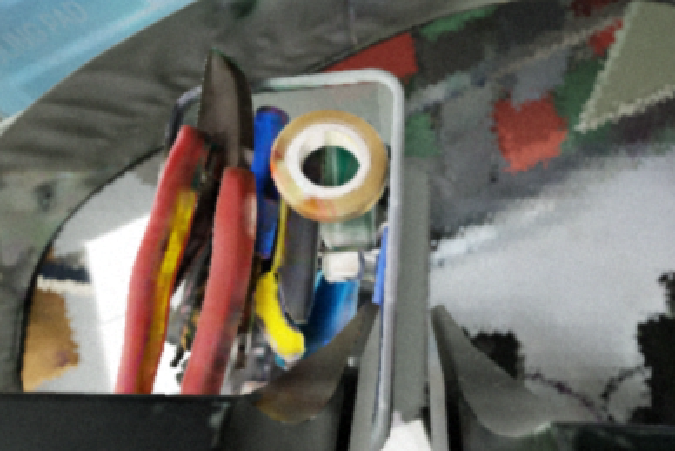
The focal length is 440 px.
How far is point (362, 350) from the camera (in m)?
0.097
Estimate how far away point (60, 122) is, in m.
0.284
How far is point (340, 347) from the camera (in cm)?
10.3
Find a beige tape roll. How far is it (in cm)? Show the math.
Position in the image: (296, 185)
Opposite edges: (271, 166), (387, 166)
Span in the image = 387 - 271 = 116 px
Physical span ≈ 4.9 cm
Depth = focal length · physical span / span in the image = 440 · 4.9 / 116 = 18.6 cm
